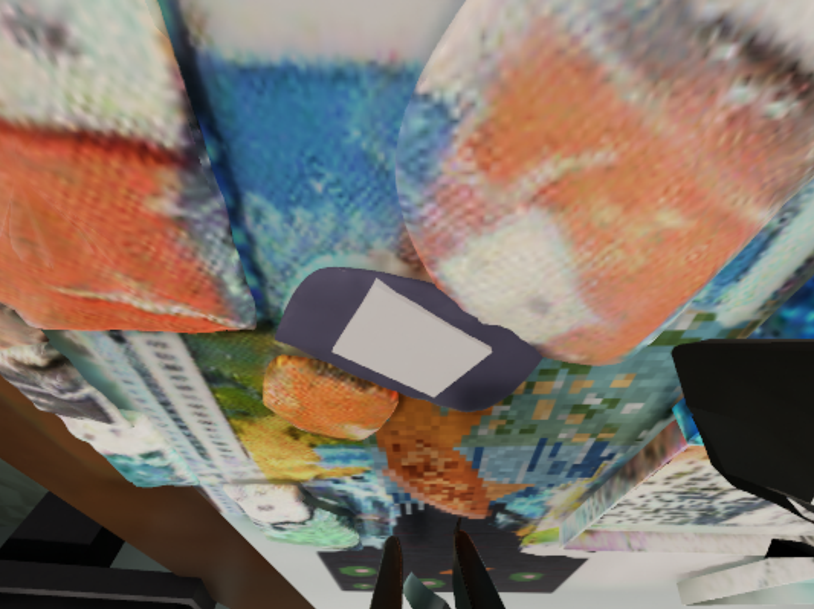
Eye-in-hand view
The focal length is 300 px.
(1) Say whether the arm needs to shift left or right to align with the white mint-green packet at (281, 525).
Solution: left
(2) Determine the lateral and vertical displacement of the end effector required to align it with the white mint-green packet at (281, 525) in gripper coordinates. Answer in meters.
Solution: left: 0.056 m, down: 0.023 m
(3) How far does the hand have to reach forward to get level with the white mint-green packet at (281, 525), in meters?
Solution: roughly 0.022 m
